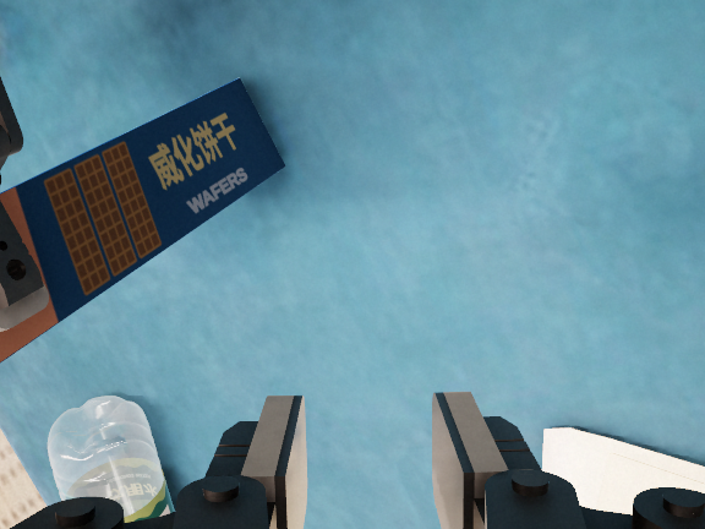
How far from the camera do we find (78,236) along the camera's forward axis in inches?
11.20

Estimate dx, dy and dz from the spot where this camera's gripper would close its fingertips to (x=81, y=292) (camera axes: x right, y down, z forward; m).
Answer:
(-0.095, -0.026, 0.127)

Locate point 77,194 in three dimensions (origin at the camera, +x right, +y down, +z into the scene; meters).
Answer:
(-0.096, -0.025, 0.288)

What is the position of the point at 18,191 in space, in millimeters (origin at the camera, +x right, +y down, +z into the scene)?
(-109, -24, 270)

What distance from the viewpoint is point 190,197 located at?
33.1cm

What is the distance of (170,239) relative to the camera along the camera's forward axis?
12.50 inches

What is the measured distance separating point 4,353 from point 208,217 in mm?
108

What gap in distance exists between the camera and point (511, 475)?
0.117 metres

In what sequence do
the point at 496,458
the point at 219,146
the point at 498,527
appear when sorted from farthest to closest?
the point at 219,146 > the point at 496,458 > the point at 498,527

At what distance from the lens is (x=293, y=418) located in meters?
0.142

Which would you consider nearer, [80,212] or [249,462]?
[249,462]

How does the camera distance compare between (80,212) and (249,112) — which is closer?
(80,212)

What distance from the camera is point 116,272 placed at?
293mm

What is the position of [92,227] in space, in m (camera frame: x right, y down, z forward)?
(-0.091, -0.013, 0.290)

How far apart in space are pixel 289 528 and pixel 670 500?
0.176ft

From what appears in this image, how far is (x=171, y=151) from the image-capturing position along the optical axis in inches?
12.98

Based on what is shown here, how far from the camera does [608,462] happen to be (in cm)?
35.9

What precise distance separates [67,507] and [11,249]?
0.522 ft

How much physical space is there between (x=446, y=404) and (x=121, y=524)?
0.062 meters

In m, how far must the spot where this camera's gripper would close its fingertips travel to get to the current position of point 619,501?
0.250

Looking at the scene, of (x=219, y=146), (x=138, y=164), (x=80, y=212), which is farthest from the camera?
(x=219, y=146)

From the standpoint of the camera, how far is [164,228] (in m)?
0.316

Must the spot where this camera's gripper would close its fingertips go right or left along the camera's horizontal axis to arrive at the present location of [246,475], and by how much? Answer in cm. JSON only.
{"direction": "left", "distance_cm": 1.9}

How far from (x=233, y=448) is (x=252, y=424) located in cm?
1.1

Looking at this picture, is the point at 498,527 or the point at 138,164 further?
the point at 138,164

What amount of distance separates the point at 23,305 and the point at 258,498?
0.169 meters

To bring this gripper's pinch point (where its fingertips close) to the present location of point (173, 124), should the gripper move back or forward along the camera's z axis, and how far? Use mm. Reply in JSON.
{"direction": "forward", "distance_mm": 181}
